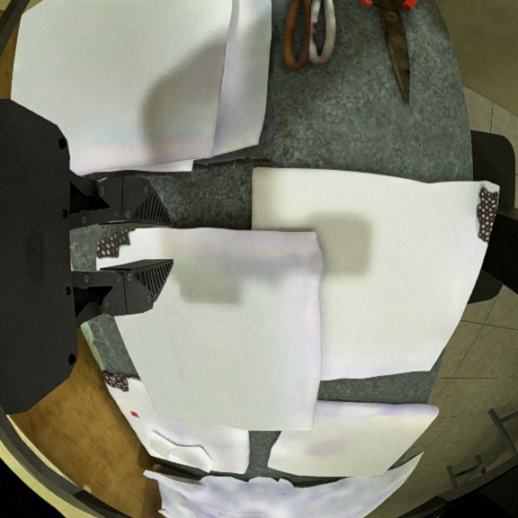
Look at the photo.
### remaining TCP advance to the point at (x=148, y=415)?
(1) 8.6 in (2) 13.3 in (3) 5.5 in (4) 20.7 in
(3) 5.5 in

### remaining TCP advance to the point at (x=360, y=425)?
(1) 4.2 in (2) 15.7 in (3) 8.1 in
(1) 4.2 in

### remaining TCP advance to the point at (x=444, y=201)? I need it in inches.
0.9 in.

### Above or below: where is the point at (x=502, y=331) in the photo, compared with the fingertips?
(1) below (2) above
(1) below

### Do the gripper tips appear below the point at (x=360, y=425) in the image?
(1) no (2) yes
(1) no

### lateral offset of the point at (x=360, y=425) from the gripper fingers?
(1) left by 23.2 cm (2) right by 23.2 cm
(2) right by 23.2 cm

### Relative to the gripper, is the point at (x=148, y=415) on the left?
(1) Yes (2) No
(1) Yes

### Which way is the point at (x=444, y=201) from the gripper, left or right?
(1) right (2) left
(1) right

